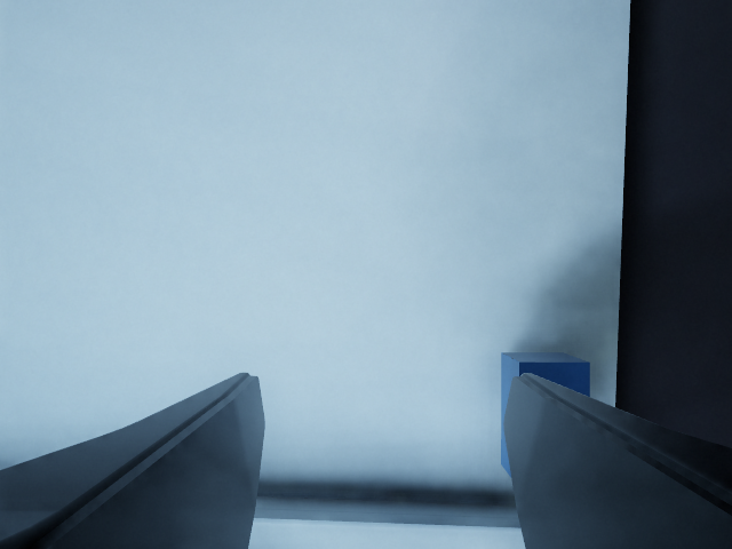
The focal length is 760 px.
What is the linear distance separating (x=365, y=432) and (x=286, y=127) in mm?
63

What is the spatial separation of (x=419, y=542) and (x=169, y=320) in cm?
6.4

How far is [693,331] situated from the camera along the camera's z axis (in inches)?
6.26

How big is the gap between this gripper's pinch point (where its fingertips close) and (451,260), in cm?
5.1

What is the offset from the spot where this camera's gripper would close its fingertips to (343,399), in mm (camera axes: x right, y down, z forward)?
(-7, 8, 44)

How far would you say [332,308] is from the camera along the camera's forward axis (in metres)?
0.15

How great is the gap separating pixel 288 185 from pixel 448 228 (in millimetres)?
33

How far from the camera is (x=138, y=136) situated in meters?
0.15

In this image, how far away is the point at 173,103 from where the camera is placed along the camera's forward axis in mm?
152

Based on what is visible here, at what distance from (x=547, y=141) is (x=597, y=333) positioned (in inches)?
1.57

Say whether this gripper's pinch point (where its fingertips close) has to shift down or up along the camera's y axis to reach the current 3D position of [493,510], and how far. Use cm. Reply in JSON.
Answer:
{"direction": "down", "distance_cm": 2.9}

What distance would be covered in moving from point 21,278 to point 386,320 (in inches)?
2.89

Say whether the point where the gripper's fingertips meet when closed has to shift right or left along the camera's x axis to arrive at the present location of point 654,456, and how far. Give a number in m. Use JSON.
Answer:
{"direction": "right", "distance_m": 0.020}

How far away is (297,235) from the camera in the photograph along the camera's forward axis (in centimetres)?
15.2

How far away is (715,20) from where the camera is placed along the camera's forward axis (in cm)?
15.9

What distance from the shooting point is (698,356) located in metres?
0.16

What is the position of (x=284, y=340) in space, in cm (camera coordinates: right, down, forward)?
(-1.6, 1.3, 15.2)

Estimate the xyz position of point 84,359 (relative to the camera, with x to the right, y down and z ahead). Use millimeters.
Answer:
(-56, 17, 152)

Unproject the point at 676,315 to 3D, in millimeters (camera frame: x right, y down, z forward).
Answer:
(65, 9, 159)

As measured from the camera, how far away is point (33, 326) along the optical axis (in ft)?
0.50

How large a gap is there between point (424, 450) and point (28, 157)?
9.9cm

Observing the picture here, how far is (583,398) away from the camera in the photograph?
0.08 metres
